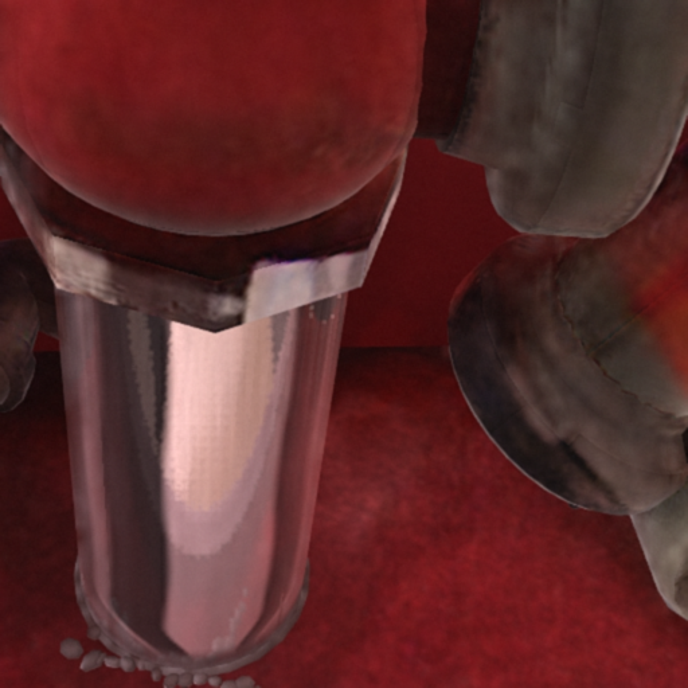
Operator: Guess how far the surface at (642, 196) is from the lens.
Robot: 26.2 cm
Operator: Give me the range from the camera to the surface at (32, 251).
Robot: 40.3 cm
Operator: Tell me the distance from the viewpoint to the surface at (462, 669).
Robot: 44.3 cm
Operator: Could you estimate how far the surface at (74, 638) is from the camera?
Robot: 43.5 cm
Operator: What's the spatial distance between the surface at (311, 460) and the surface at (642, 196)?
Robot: 15.2 cm
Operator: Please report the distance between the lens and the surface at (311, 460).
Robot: 37.7 cm
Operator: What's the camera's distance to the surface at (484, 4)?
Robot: 24.9 cm
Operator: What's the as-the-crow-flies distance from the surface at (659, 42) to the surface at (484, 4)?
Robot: 3.6 cm
